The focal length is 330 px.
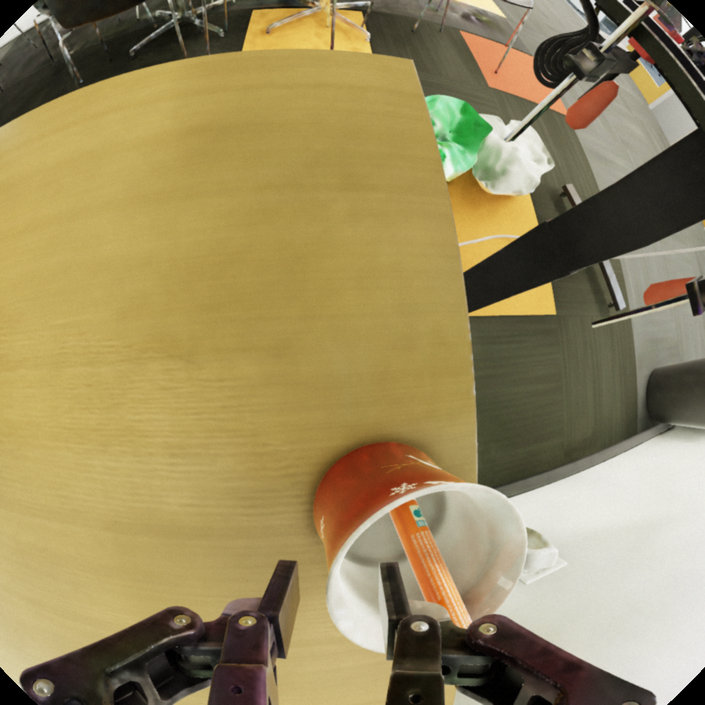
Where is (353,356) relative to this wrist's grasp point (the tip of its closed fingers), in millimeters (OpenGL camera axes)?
(6, 90, -95)

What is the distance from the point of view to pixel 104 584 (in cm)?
15.7

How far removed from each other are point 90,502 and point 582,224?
0.575 metres

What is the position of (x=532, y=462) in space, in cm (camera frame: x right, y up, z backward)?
(66.8, -40.8, -103.5)

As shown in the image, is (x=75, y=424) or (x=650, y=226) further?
(x=650, y=226)

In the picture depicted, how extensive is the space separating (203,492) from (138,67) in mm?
1910

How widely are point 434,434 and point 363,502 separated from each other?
96mm

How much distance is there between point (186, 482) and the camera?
0.180m

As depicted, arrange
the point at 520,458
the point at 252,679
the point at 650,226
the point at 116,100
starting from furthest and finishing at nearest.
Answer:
the point at 520,458
the point at 650,226
the point at 116,100
the point at 252,679

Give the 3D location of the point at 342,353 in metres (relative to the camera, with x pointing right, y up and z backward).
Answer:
(-0.006, -0.001, -0.204)

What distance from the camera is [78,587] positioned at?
15.1cm

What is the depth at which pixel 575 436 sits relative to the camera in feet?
3.541

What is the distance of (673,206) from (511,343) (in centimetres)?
90.4

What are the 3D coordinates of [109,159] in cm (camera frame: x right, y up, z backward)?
(-20.1, 16.0, -18.3)

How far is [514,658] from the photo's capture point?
4.6 cm

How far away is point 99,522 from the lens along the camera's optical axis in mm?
164

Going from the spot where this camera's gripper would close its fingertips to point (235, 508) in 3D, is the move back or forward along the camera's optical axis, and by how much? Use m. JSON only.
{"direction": "forward", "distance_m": 0.075}

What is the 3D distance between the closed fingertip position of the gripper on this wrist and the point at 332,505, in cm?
4.8

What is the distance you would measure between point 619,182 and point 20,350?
591 millimetres

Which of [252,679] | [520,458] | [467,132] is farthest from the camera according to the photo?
[520,458]

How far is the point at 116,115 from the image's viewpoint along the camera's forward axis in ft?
0.606

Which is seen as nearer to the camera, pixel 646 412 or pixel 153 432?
pixel 153 432

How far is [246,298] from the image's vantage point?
0.644 ft

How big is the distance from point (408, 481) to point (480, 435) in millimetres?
990

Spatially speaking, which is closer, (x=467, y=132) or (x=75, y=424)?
(x=75, y=424)

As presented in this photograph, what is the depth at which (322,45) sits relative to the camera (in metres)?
1.051

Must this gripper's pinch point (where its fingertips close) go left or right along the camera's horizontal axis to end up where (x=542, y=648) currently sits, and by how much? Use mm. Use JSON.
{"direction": "right", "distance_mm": 52}
